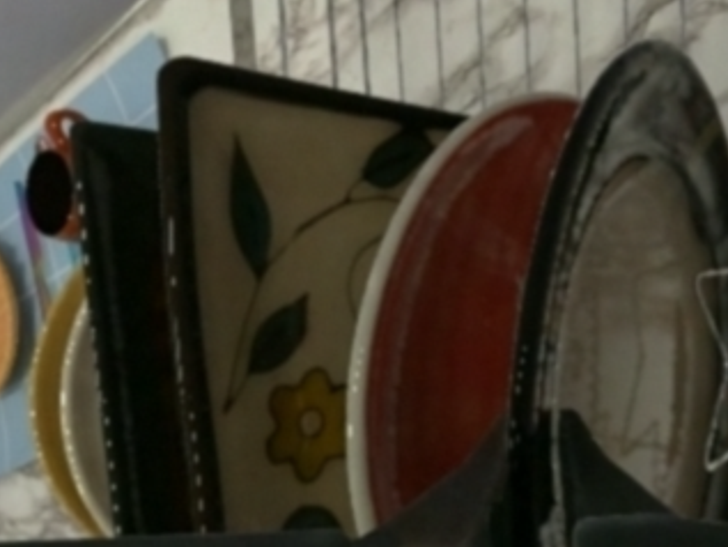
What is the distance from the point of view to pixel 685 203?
8.10 inches

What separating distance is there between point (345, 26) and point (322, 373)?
33.1 centimetres

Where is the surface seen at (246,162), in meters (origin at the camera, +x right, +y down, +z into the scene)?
(-0.026, -0.031, 0.188)

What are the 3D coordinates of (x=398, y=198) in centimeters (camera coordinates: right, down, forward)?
(1.8, -2.6, 21.9)

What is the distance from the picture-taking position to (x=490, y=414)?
0.19 meters

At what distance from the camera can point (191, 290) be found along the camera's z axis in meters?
0.17

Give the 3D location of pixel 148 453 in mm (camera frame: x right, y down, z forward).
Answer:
(-59, 58, 209)

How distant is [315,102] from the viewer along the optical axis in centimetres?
19.1

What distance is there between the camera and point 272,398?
0.616 feet

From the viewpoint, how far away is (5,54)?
690 mm

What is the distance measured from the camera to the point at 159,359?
21.6 centimetres

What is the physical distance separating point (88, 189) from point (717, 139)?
0.706ft

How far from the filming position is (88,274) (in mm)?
202

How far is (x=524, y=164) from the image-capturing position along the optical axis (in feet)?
0.66
